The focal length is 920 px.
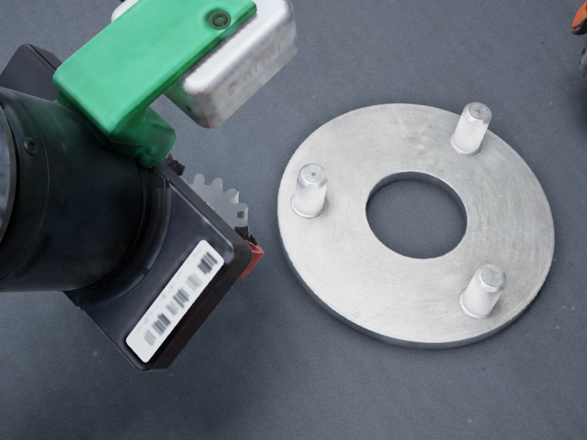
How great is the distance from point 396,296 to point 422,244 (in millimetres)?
38

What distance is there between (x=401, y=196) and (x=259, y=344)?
0.359 feet

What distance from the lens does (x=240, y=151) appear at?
0.469 meters

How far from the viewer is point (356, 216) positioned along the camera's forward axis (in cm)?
44.5

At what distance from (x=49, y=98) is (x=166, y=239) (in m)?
0.065

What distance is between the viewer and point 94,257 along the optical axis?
261 mm

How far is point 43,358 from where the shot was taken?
0.401 meters

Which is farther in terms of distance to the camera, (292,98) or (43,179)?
(292,98)

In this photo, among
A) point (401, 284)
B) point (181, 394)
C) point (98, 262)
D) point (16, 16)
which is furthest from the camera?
point (16, 16)

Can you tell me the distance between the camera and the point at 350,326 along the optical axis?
42.0cm

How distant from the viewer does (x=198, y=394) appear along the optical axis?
0.399 meters

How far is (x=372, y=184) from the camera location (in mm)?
455

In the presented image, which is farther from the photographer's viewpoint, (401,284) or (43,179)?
(401,284)

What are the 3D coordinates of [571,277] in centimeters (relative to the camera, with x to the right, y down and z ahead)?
(13.6, 2.8, 44.7)

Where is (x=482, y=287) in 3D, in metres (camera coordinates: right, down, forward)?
(0.083, 0.030, 0.402)

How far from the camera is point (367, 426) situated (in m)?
0.398

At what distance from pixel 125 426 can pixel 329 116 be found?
19.4cm
